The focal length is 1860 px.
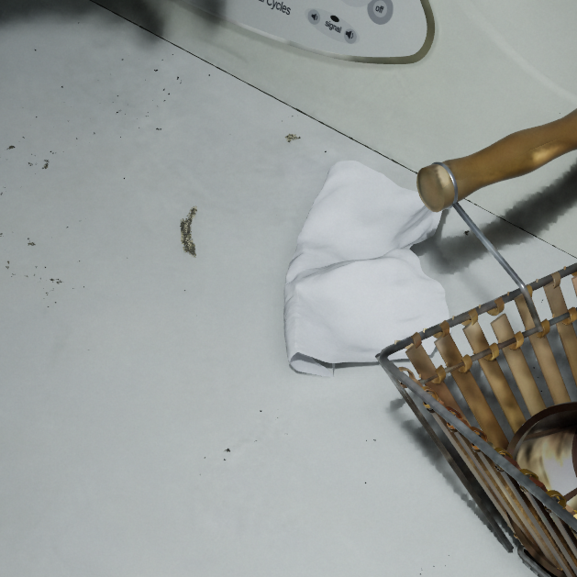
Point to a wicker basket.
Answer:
(486, 461)

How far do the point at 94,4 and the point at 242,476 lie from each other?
1.432 ft

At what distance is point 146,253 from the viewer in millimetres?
1024

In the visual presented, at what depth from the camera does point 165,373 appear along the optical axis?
95.1 cm

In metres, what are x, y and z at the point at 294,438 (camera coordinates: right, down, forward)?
(0.003, 0.074, 0.917)

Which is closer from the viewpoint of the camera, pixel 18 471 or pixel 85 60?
pixel 18 471

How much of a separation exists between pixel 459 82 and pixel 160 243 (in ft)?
0.633

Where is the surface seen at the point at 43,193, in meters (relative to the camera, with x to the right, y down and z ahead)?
(-0.140, -0.054, 1.063)

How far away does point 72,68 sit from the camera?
1161 mm

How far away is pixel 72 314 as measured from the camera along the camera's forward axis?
0.984 m

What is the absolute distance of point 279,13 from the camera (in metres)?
1.128

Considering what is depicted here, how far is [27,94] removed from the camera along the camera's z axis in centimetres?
113.8

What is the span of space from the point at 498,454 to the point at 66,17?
0.555 meters

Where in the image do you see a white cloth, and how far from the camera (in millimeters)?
[347, 303], 971 millimeters

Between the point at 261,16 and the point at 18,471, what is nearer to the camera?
the point at 18,471

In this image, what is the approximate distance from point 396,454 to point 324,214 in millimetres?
173

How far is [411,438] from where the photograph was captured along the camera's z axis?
3.014 feet

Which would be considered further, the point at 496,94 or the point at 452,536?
the point at 496,94

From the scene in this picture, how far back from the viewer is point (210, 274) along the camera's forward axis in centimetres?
101.1
